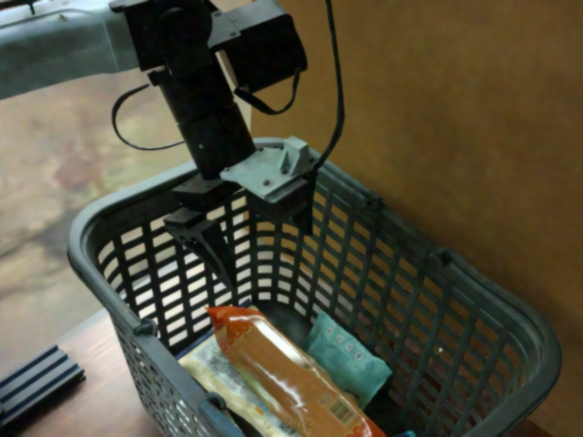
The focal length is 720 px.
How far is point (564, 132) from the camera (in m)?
0.68
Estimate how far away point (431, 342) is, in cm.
76.3
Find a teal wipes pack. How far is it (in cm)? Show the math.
Location: (358, 368)
Endpoints: (329, 374), (357, 341)
Apparent span = √((357 - 329)² + (374 - 341)²) = 43 px
True span ≈ 5.2 cm
Depth = focal length × true span / apparent span = 720 × 5.2 / 43 = 87.1 cm
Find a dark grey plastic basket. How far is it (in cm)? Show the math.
Location: (466, 280)
Endpoints: (96, 298), (519, 298)
Apparent span = 519 - 96 = 423 px
True span ≈ 38.6 cm
Depth = focal length × true span / apparent span = 720 × 38.6 / 423 = 65.7 cm
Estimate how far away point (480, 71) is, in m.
0.71
